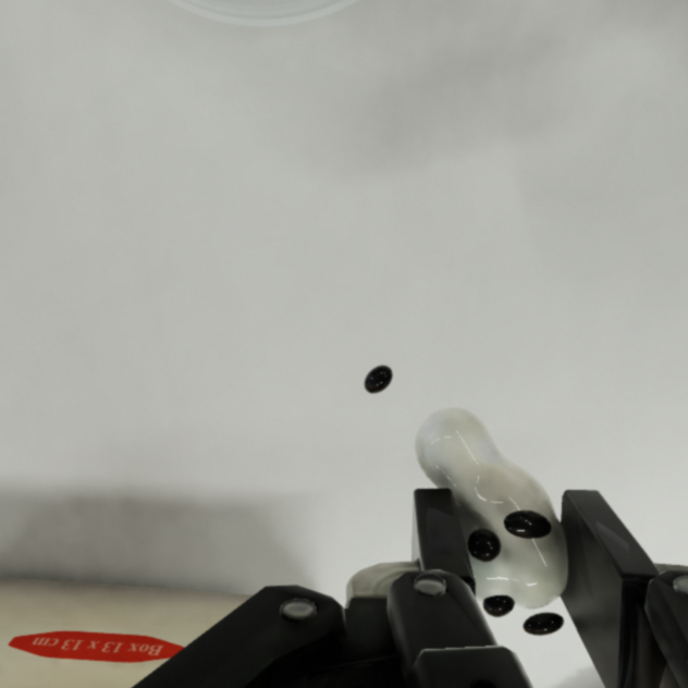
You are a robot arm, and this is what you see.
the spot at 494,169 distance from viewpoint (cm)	27
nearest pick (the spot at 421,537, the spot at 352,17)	spot at 421,537
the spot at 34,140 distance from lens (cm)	28
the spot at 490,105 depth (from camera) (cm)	26
